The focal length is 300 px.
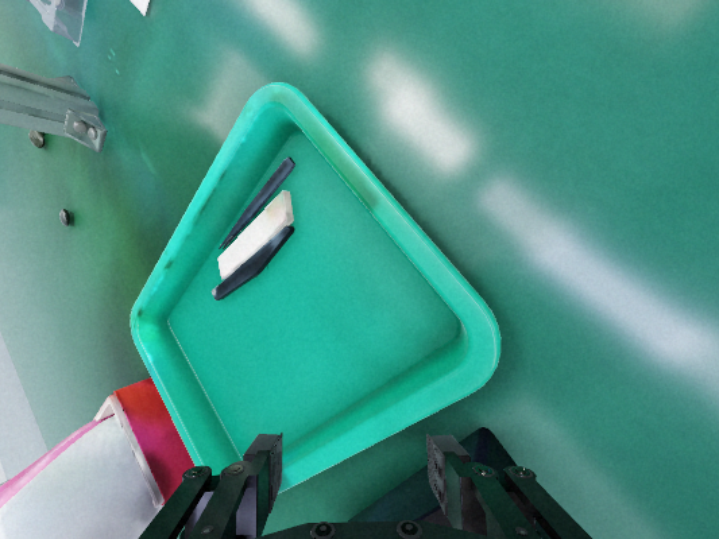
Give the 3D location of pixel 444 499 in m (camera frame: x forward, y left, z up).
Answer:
(0.095, -0.026, -0.071)

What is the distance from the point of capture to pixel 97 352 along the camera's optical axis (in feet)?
1.276

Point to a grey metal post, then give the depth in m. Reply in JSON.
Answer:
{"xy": [12, 96], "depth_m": 0.262}

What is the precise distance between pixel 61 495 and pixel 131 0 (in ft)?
1.409

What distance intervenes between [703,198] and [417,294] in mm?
117

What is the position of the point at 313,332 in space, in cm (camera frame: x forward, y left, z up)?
(21.1, 3.4, -4.4)

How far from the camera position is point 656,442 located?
13.6 centimetres

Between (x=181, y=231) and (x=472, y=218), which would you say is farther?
(x=181, y=231)

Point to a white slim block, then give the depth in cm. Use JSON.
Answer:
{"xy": [273, 225], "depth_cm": 20.7}

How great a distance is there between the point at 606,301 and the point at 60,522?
0.388 metres

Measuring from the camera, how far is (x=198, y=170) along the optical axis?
9.89 inches

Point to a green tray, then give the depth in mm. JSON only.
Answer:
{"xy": [305, 337], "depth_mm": 215}

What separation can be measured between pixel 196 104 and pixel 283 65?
0.097 meters

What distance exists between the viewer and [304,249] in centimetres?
20.6

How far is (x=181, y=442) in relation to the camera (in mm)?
298

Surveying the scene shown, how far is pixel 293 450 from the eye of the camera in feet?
0.710

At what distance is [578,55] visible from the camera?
0.435 feet

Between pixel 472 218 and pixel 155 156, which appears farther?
pixel 155 156

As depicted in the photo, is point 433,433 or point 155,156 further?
point 155,156

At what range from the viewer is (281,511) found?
25.2cm
